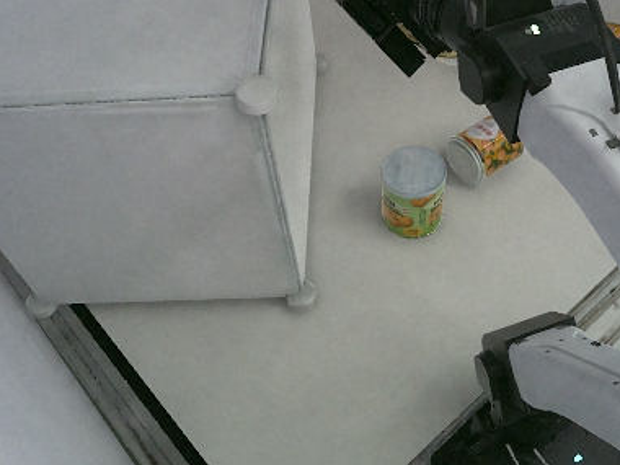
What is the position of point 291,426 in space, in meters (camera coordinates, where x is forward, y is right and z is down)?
(0.716, -0.019, 0.200)

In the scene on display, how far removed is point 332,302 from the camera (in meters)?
0.798

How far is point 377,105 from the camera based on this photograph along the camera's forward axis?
98.2 centimetres

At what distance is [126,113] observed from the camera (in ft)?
1.897

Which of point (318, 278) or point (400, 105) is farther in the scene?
point (400, 105)

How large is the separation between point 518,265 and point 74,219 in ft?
1.604

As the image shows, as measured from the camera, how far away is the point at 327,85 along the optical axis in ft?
3.334

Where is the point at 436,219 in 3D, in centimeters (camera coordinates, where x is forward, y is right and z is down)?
(82.6, 15.2, -1.6)

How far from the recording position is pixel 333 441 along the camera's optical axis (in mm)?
702

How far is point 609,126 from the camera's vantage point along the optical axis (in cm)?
36.4

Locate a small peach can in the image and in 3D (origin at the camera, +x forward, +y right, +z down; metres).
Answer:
[423,211], at (0.797, 0.131, -0.025)

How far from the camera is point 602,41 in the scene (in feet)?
1.175

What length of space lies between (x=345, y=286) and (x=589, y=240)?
29.8cm

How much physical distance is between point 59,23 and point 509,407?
0.540 m

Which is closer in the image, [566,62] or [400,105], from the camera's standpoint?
[566,62]

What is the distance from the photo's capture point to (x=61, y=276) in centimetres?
77.9

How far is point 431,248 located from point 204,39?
14.59 inches

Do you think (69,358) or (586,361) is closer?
(586,361)
